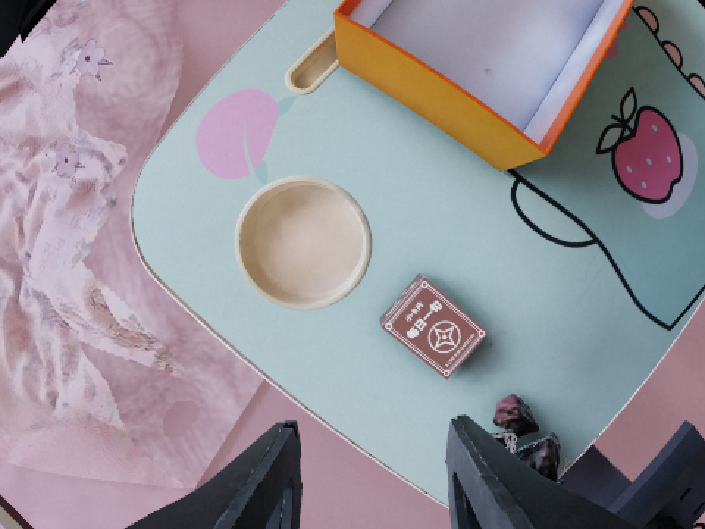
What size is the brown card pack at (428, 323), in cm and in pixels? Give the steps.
Physical size ~ 5.7 cm
Edges: (398, 297), (467, 356)
Apparent size = sqrt((467 - 398)**2 + (356 - 297)**2) = 91 px
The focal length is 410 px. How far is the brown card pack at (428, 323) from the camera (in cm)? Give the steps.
Depth = focal length * physical size / apparent size = 410 * 5.7 / 91 = 25.7 cm
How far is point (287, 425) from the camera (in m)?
0.09
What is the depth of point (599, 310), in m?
0.27
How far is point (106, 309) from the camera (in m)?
0.39
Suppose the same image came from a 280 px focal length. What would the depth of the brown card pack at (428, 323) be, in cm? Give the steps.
Depth = focal length * physical size / apparent size = 280 * 5.7 / 91 = 17.5 cm
